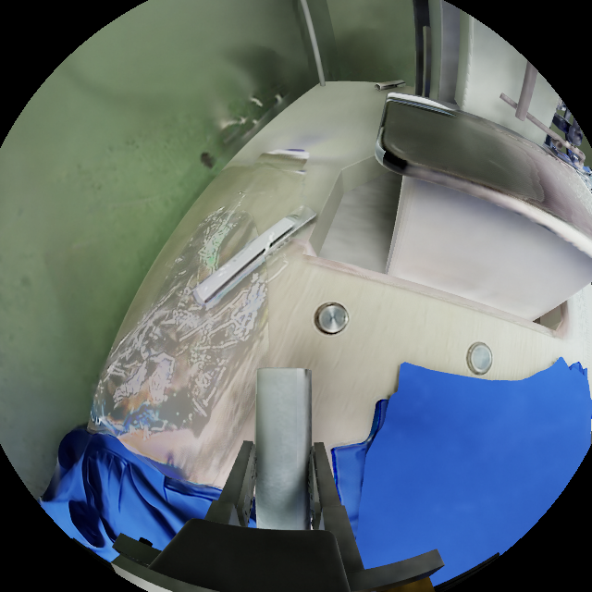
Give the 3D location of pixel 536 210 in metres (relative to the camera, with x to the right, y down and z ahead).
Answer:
(0.108, -0.039, 0.056)

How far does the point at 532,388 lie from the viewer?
3.88 inches

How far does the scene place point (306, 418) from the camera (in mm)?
89

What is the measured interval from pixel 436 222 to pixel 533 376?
151 millimetres

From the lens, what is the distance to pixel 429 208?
0.112 metres

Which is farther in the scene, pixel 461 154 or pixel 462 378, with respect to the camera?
pixel 462 378

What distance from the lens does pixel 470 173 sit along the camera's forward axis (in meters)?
0.067

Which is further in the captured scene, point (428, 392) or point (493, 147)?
point (428, 392)

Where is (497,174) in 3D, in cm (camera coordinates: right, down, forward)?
(9.2, -5.6, 6.5)

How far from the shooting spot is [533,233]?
0.079 m

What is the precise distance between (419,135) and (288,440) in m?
0.155

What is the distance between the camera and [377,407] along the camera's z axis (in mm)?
131

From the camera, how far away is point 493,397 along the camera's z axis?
10.9cm

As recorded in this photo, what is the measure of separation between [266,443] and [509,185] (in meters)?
0.156

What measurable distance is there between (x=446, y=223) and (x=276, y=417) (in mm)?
142

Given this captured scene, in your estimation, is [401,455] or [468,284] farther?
[468,284]

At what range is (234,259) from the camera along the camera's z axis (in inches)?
7.54

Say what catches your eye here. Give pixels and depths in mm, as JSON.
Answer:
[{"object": "glossy rounded rectangular plate", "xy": [436, 143], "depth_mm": 78}, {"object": "silver-white strip", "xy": [234, 265], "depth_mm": 189}]
